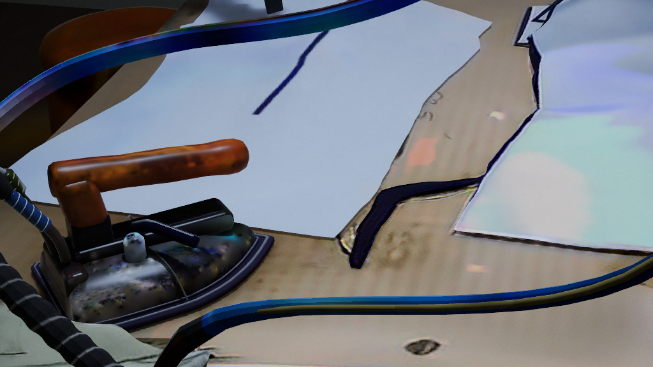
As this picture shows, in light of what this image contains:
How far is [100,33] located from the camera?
2.389 metres

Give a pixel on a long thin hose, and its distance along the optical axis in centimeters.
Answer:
(599,288), 60.9 centimeters

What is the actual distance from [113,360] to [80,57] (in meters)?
0.258

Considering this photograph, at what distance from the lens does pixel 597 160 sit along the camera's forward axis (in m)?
1.211

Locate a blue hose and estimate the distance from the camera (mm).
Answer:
[370,10], 620 mm

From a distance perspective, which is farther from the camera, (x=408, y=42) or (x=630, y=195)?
(x=408, y=42)

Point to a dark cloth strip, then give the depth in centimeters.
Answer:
[366, 237], 112.9 centimeters

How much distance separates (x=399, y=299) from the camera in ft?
2.229

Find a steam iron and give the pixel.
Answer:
[183, 261]

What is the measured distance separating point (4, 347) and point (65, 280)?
8.3 cm

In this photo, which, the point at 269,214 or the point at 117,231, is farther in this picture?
the point at 269,214

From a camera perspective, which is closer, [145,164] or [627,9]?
[145,164]

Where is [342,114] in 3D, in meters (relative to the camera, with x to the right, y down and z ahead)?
(0.018, -0.078, 1.383)

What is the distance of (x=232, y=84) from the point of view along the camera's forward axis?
148.4 centimetres

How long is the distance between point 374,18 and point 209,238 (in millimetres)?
662

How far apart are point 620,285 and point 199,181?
70.2 cm

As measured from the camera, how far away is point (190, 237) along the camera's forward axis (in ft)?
3.345

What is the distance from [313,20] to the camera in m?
0.629

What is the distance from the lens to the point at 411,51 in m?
1.548

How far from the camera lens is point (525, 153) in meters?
1.245

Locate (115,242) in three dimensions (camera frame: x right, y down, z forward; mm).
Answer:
(-178, 50, 1042)
